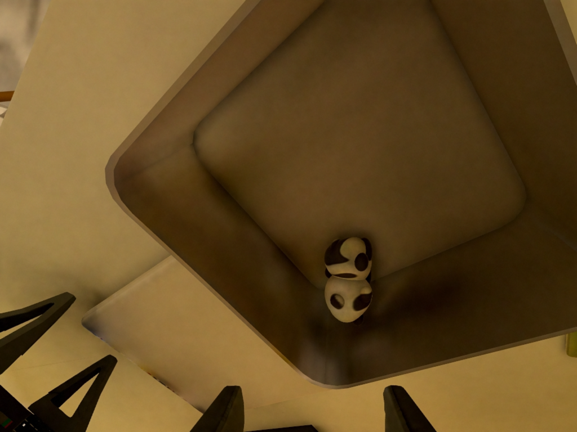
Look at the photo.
What is the distance between the camera and the black white panda figurine at column 344, row 294, in cm? A rough figure will do.
The distance from the camera to the black white panda figurine at column 344, row 294 comes out to 19 centimeters.

Is the surface at column 511, row 282 more remote from the camera than the surface at column 311, row 0? Reply YES or NO.
YES

From the camera's point of view, is the surface at column 507, row 187 more than 30 centimeters away? Reply YES or NO.
NO

how far away is the surface at column 511, row 282 from the black white panda figurine at column 344, row 294
[cm] A rough figure will do.
Going straight from the black white panda figurine at column 344, row 294 to the surface at column 511, row 282 covers 9 centimeters.

